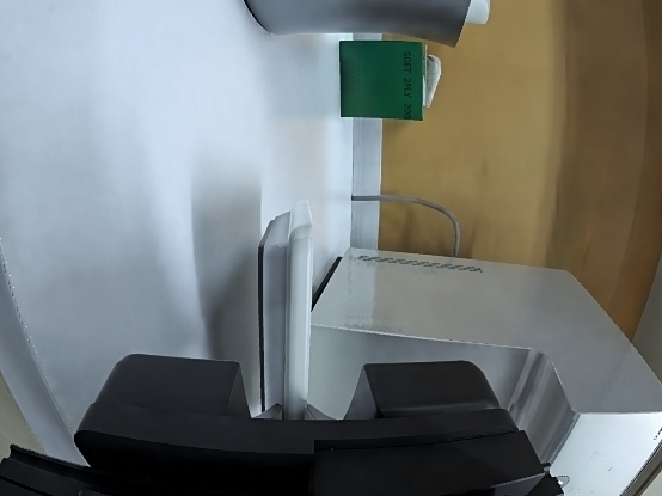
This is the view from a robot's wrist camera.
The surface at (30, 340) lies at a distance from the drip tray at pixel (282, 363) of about 95 mm.
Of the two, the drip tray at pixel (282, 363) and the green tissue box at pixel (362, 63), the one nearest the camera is the drip tray.
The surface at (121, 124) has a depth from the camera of 112 mm.
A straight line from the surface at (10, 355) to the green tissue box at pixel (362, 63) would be 498 mm long.
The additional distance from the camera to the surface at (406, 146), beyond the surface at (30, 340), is 547 mm.
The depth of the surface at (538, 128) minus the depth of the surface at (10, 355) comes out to 469 mm.
